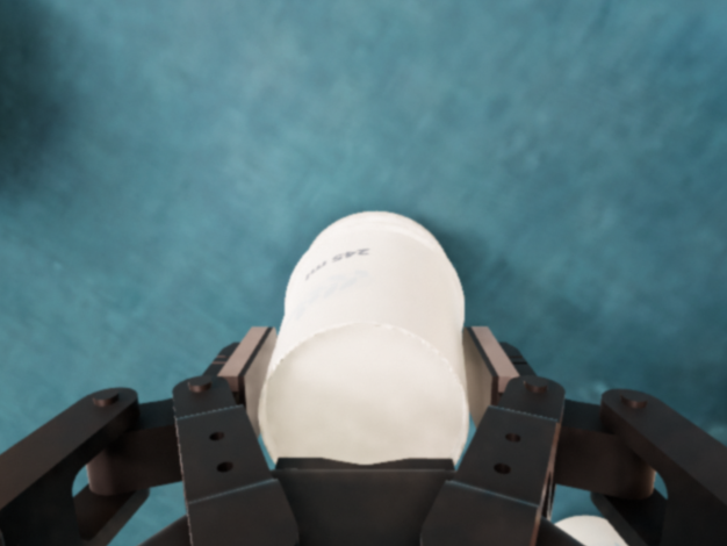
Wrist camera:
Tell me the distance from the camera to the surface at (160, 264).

The surface at (160, 264) sits 24.8 cm from the camera.

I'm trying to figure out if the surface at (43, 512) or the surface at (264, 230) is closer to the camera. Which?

Out of the surface at (43, 512) and the surface at (264, 230), closest to the camera is the surface at (43, 512).

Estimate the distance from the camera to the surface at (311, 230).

The surface at (311, 230) is at a depth of 24.1 cm.

